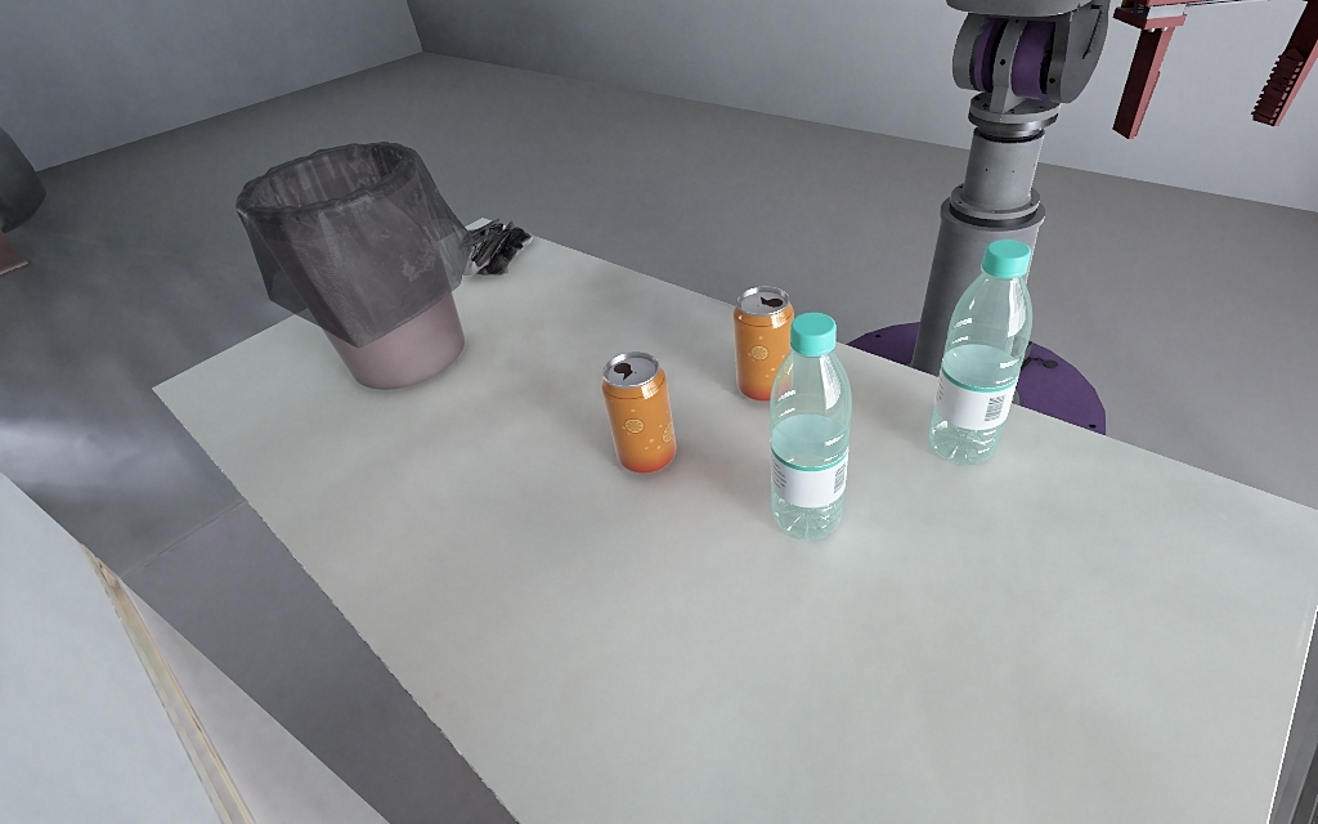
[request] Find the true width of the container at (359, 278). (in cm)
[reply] 22.0 centimeters
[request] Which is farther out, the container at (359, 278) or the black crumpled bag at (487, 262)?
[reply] the black crumpled bag
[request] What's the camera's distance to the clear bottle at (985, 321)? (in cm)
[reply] 54.8 centimeters
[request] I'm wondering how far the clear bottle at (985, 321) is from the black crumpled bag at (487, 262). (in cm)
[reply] 75.6 centimeters
